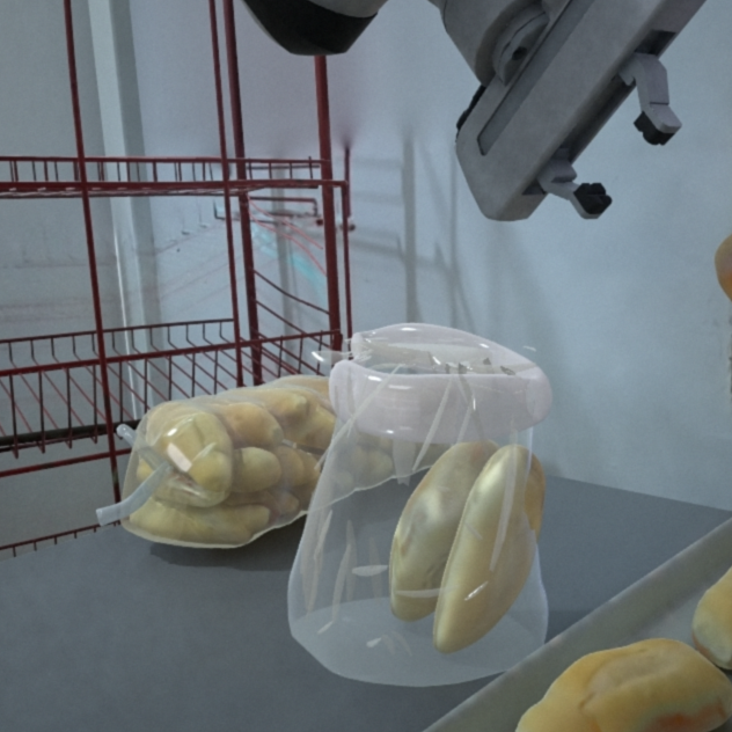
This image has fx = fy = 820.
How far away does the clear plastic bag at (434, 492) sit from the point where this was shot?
0.500m.
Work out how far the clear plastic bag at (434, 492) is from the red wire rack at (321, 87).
0.743m.
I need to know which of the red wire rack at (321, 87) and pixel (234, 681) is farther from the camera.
The red wire rack at (321, 87).
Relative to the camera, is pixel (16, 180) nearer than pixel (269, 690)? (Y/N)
N.
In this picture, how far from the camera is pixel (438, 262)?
1.141m.
